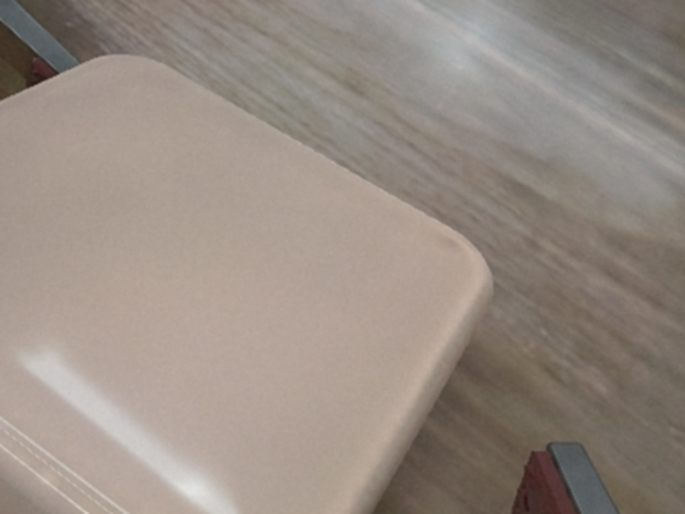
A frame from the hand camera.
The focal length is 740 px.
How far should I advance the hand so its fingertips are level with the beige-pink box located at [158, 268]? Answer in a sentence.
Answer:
Ignoring sideways offset, the beige-pink box is ahead of the fingertips along the gripper's pointing direction by 0.9 inches.
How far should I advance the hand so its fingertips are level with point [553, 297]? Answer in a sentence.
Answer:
Ignoring sideways offset, point [553, 297] is ahead of the fingertips along the gripper's pointing direction by 3.2 inches.
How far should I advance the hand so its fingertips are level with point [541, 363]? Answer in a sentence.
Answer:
Ignoring sideways offset, point [541, 363] is ahead of the fingertips along the gripper's pointing direction by 2.6 inches.
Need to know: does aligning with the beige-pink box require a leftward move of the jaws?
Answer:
yes
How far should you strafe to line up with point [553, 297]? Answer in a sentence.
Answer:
The arm's lateral step to align the jaws with point [553, 297] is 3.2 inches right.
